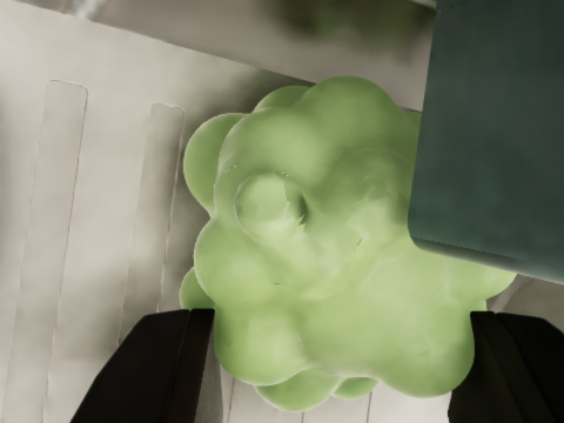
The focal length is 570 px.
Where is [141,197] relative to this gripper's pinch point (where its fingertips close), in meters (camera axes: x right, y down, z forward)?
(-0.035, -0.027, 0.013)

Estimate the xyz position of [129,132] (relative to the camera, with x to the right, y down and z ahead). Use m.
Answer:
(-0.027, -0.014, 0.102)

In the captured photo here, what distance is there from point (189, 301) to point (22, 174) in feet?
0.114

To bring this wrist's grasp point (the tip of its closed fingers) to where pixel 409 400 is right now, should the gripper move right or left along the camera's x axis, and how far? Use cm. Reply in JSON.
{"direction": "right", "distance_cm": 2.1}

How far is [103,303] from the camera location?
10.1cm

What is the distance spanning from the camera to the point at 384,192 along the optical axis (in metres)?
0.072

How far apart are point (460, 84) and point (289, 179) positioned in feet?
0.073

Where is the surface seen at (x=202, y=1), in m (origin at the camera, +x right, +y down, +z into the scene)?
(-0.011, -0.030, 0.081)

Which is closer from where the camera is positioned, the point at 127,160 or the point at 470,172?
the point at 470,172

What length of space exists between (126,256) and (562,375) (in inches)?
2.84

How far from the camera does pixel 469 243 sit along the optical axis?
59 mm

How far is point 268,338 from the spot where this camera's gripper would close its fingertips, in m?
0.017

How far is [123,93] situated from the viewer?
10.1 cm

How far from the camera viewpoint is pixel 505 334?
0.082m

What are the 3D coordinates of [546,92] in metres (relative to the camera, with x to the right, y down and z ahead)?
(0.024, -0.011, 0.052)

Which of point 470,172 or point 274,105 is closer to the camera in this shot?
point 470,172

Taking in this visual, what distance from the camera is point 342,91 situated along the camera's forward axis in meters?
0.085

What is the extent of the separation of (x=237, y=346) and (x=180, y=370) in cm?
1.0

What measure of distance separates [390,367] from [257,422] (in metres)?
0.044

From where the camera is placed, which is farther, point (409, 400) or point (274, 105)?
point (409, 400)

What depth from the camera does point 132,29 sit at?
9.9cm

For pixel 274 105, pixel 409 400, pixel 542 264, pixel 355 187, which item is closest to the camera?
pixel 542 264

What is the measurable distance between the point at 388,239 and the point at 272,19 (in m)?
0.037

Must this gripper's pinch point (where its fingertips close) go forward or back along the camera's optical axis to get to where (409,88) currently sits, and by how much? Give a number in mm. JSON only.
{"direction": "forward", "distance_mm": 22}

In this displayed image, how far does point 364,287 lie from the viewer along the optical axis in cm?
7.8

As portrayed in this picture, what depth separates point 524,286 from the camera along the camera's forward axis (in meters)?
0.141

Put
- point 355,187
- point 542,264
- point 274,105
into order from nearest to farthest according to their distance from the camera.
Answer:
point 542,264 < point 355,187 < point 274,105
